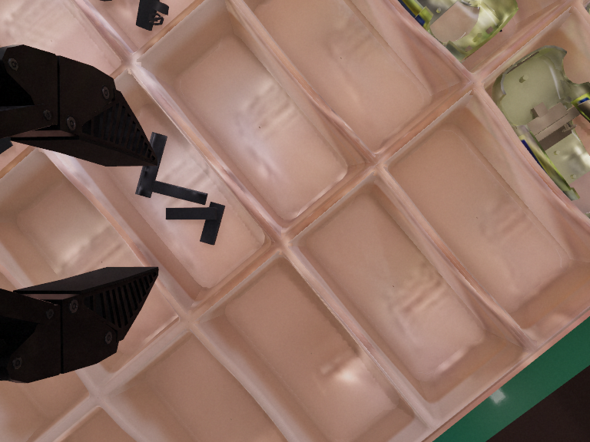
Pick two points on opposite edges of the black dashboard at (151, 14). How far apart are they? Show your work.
Physical size ≈ 1.7 cm
Opposite edges: (137, 12), (162, 16)
Size in the image = √((162 − 137)² + (16 − 12)²) = 25 px
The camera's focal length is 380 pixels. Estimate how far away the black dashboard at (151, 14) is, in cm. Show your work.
Depth = focal length × physical size / size in the image = 380 × 1.7 / 25 = 25.8 cm
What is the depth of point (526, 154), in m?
0.247
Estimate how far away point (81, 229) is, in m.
0.293
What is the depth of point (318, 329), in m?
0.286
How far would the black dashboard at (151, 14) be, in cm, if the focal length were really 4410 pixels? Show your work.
Depth = focal length × physical size / size in the image = 4410 × 1.7 / 25 = 299.9 cm
